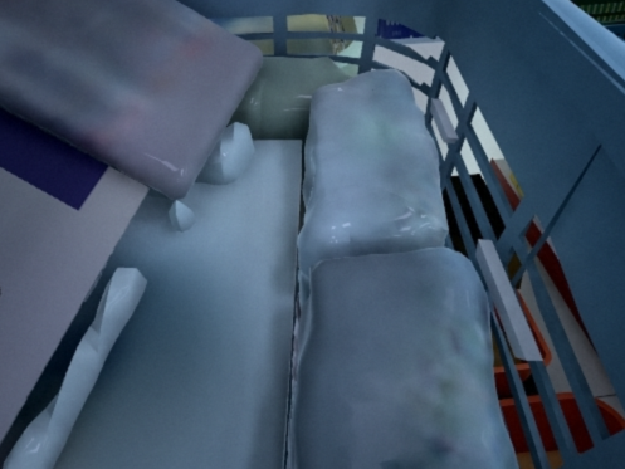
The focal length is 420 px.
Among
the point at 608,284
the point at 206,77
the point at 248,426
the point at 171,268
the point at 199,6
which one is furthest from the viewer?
the point at 199,6

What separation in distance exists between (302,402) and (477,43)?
0.100m

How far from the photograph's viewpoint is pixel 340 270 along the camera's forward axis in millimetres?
87

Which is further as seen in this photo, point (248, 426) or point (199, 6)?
point (199, 6)

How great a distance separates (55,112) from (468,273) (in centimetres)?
11.4

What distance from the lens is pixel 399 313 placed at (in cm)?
7.8

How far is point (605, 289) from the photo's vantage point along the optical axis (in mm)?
59

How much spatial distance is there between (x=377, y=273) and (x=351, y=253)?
14mm

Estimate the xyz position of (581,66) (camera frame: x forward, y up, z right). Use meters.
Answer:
(0.067, 0.028, 0.046)

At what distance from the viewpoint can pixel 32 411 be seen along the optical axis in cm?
8.9

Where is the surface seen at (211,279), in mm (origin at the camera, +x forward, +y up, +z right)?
(109, -11, -25)

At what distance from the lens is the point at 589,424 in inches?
2.35

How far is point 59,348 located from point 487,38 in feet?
0.414

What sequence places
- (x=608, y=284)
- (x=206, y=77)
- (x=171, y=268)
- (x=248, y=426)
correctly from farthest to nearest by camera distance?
1. (x=206, y=77)
2. (x=171, y=268)
3. (x=248, y=426)
4. (x=608, y=284)

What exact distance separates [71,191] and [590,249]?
11.8 centimetres

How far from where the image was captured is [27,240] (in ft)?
0.339

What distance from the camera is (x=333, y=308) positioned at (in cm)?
8.0

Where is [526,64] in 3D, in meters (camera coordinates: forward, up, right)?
(0.085, 0.036, 0.046)

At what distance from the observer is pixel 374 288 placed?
0.083m

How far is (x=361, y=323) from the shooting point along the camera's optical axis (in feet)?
0.254

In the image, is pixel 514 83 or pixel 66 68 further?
pixel 66 68

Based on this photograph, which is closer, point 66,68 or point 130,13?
point 66,68

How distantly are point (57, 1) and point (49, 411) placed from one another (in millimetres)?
127
